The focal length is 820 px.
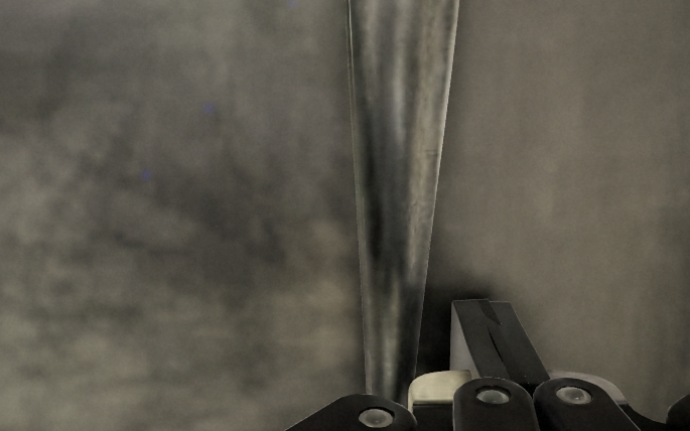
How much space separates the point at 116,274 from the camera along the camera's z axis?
0.143m

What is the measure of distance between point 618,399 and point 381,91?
6.5 centimetres

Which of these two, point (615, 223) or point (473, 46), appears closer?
point (473, 46)

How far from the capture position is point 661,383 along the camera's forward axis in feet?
0.622

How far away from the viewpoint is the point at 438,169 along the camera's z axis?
0.510 feet

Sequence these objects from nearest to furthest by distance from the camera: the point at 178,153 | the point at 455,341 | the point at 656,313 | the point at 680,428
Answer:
the point at 680,428 < the point at 178,153 < the point at 455,341 < the point at 656,313

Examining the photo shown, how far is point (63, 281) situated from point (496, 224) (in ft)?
0.272

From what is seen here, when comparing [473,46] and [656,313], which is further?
[656,313]

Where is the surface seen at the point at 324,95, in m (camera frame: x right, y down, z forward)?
(-0.004, -0.022, 0.147)

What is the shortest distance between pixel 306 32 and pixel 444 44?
0.025 metres

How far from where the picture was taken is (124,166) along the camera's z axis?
139 millimetres

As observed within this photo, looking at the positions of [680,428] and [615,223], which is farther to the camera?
[615,223]

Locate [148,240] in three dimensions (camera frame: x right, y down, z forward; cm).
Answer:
(-3.4, 0.4, 14.3)

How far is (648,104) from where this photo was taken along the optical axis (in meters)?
0.171

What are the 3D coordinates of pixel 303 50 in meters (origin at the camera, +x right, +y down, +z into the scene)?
(-0.007, -0.029, 0.144)

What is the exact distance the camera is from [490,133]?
0.525ft

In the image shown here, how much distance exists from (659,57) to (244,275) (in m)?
0.095

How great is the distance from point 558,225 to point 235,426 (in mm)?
77

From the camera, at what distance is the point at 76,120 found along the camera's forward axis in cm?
13.4

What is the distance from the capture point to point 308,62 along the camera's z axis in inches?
5.69

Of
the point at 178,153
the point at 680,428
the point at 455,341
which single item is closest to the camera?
the point at 680,428

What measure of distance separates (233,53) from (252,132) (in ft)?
0.046

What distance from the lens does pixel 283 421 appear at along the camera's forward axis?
0.529 feet
